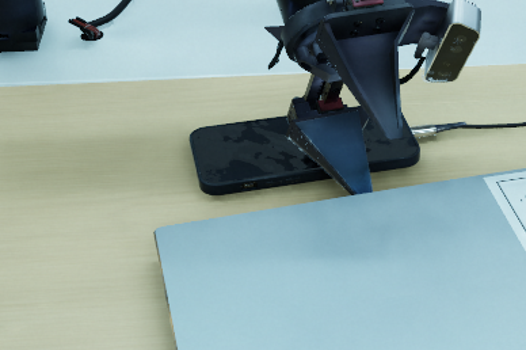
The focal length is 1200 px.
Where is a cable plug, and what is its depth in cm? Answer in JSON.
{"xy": [423, 132], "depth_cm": 90.7}
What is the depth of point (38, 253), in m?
0.789
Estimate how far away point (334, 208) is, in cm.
79.7
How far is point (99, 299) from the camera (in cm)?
75.2
